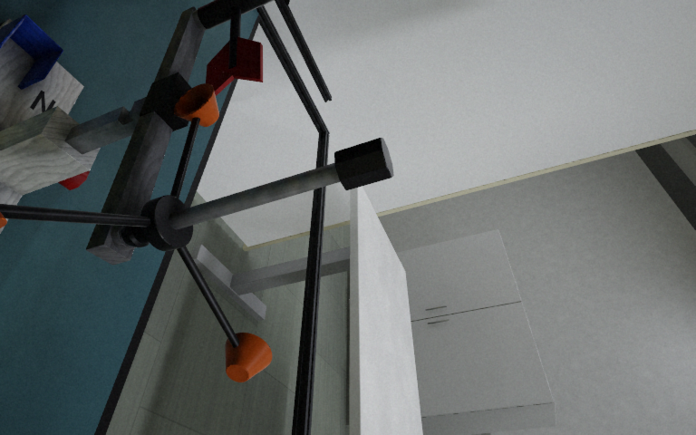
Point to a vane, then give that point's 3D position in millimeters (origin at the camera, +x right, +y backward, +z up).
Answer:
(222, 67), at (-75, -244, 90)

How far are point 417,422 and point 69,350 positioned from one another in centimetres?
126.1

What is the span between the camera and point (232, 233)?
1.86 metres

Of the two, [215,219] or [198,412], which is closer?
[198,412]

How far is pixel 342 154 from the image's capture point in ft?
0.46

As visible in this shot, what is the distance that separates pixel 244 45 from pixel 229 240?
1662mm

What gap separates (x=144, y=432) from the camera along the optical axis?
1175 millimetres

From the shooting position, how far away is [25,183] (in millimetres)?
254

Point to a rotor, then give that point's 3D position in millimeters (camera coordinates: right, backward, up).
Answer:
(161, 232), at (-71, -156, -6)

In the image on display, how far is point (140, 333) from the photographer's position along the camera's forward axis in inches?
13.85

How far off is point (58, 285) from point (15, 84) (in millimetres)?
141

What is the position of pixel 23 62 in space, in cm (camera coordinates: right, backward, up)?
(-22.8, -28.7, 10.9)

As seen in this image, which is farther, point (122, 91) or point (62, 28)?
point (122, 91)

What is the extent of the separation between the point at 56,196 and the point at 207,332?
134.3cm

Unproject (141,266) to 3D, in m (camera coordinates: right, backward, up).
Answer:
(-0.187, -0.370, -0.045)

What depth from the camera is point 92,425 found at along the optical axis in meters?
0.29

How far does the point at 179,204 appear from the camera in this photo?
0.17 m

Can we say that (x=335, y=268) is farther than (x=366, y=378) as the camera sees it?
Yes

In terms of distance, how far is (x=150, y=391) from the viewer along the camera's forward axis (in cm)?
123.0
